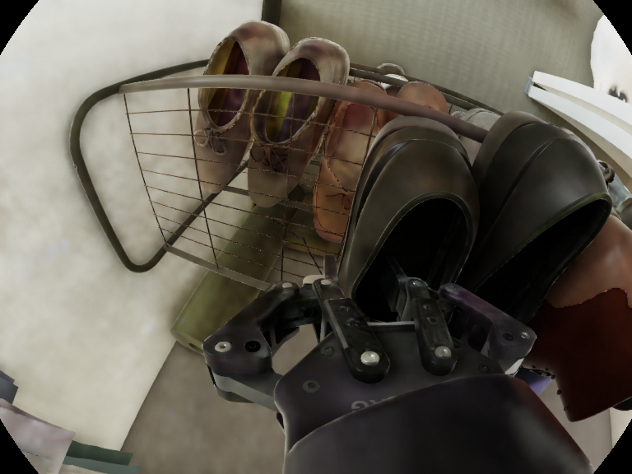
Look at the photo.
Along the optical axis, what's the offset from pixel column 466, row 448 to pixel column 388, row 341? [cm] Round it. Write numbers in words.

Six centimetres

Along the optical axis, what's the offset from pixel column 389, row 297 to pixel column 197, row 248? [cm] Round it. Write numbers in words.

Thirty-nine centimetres

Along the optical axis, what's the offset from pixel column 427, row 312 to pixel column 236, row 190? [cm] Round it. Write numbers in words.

Forty-three centimetres

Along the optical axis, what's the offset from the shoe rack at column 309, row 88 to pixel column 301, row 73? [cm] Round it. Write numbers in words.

Fourteen centimetres

